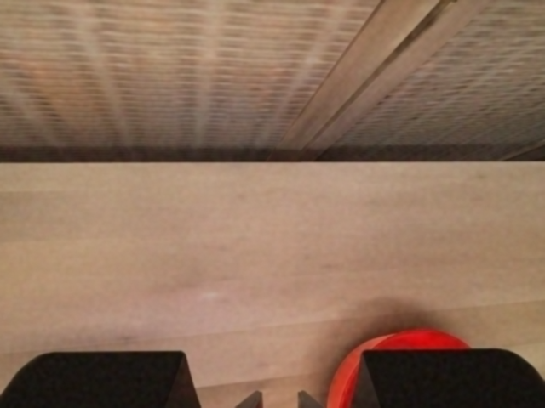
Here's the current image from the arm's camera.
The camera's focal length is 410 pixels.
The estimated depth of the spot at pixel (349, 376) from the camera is 24.5 centimeters.
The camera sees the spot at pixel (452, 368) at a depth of 4.6 centimeters.
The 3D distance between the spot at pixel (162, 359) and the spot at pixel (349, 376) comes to 22.3 centimeters.
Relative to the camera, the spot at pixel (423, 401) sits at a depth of 4.2 centimeters.
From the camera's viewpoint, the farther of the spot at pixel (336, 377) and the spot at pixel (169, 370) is the spot at pixel (336, 377).
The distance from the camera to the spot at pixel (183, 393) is 4.9 centimeters.
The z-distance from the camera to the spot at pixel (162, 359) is 4.8 centimeters.
